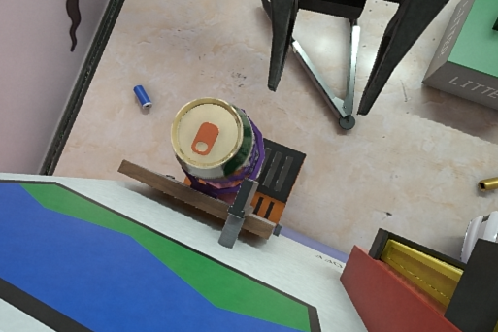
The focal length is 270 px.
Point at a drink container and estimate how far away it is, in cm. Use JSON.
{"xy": [233, 155], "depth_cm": 19.5}
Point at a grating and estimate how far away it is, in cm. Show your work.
Location: (298, 158)
Edge pixels: (265, 195), (285, 145)
Apparent size = √((285 - 265)² + (195 - 145)²) = 54 px
Real size ≈ 7.2 cm
Distance = focal length × real size / apparent size = 270 × 7.2 / 54 = 36.0 cm
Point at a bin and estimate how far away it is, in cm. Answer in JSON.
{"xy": [484, 65], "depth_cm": 33.5}
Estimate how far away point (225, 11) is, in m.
0.471
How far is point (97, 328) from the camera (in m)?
0.074
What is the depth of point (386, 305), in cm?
14.2
